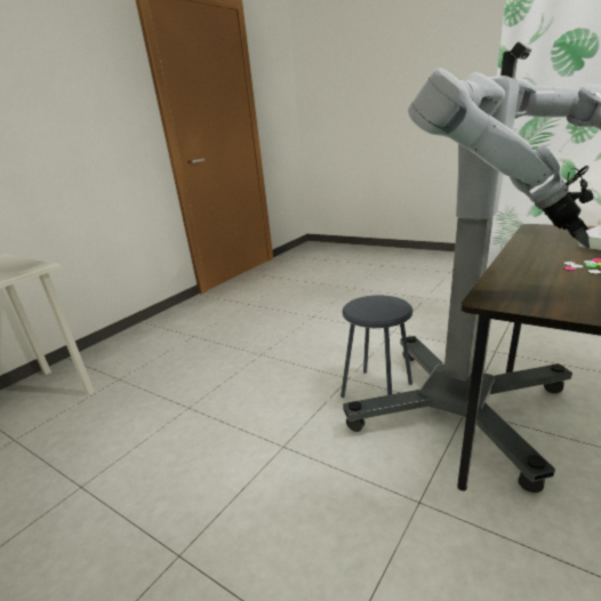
depth reading for the white storage tray located at (599, 241): 1.49 m
farther item, the stool located at (383, 311) vs the spot at pixel (411, 597): The stool located at (383, 311)
the spot at pixel (482, 523) camera depth: 1.32 m
